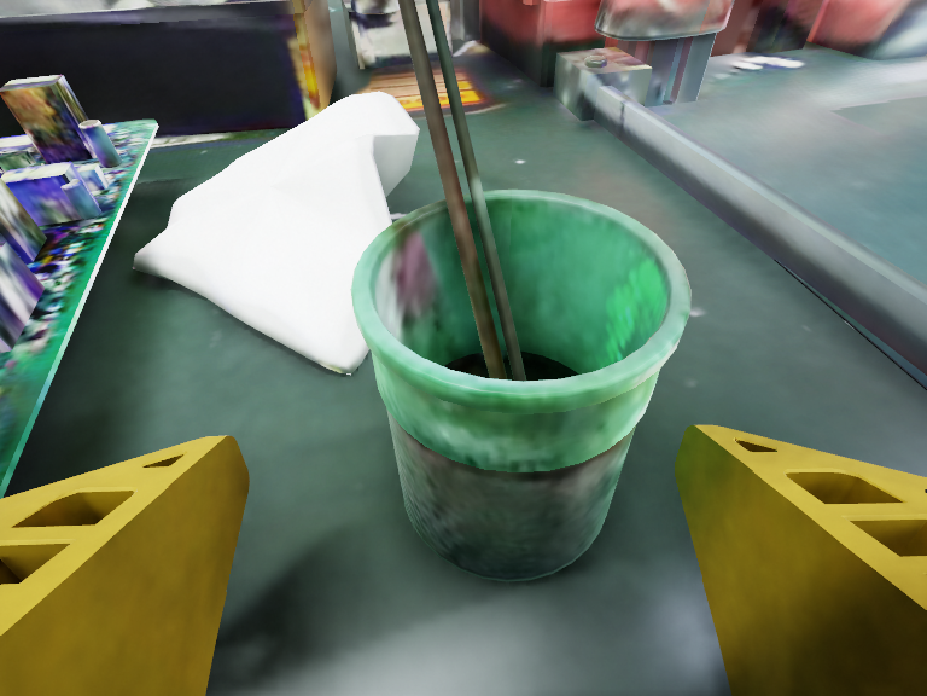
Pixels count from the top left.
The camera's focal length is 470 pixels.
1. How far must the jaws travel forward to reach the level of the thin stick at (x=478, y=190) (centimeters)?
2.8 cm
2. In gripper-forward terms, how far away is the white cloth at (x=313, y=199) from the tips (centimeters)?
13.0 cm
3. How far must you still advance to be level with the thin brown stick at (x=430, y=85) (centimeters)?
3.5 cm
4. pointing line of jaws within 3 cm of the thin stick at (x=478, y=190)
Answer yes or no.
No
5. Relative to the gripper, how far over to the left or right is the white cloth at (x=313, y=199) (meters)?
Left by 0.060 m
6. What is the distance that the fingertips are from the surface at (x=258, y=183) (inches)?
6.6 in
